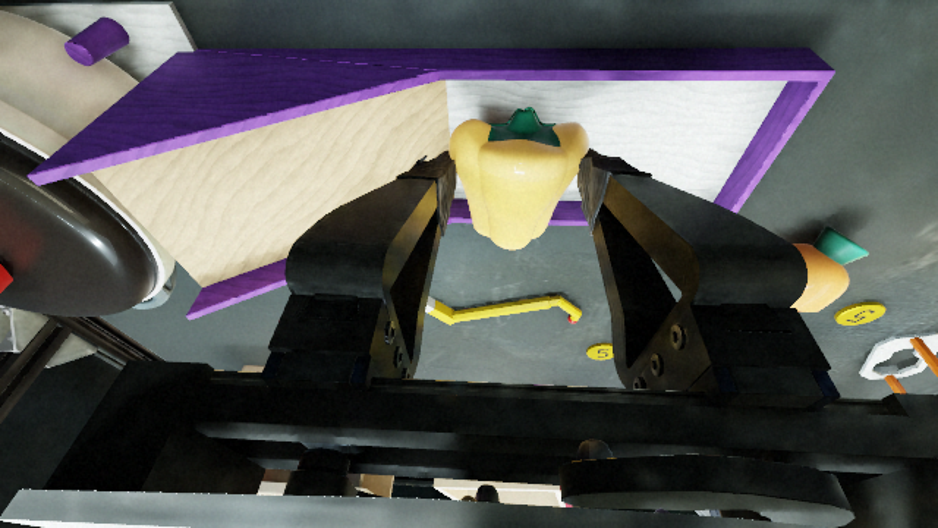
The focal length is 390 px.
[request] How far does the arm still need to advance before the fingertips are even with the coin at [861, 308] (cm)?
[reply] Approx. 2.9 centimeters
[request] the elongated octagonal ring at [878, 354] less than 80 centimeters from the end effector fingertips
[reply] Yes
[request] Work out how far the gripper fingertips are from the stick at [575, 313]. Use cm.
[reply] Approx. 15.4 centimeters
